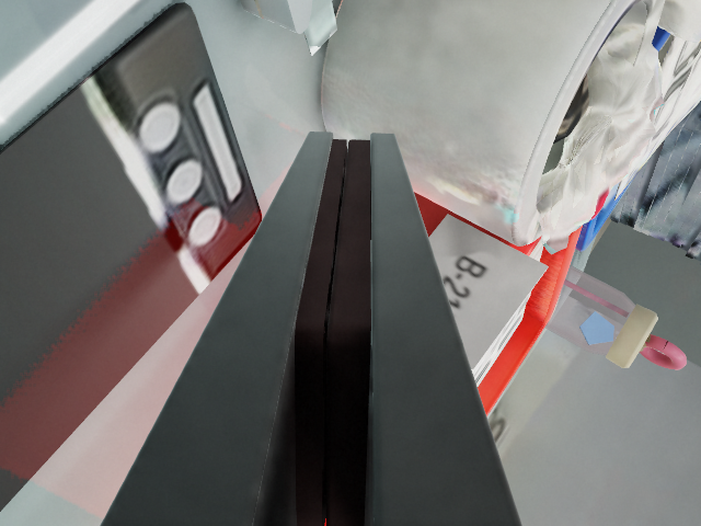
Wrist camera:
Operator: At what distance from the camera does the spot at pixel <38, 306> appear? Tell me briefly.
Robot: About 7.2 inches.
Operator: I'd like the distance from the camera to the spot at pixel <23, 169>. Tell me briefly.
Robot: It's roughly 6.2 inches from the lens.
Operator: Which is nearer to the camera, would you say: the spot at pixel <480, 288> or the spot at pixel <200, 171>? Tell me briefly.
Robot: That would be the spot at pixel <200, 171>.
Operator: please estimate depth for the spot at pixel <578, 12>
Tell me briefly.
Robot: The spot at pixel <578, 12> sits about 7.9 inches away.
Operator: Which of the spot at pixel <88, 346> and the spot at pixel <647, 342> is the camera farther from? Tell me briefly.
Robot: The spot at pixel <647, 342>.
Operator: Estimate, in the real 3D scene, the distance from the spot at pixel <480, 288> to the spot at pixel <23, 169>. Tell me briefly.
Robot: Just about 7.3 inches.
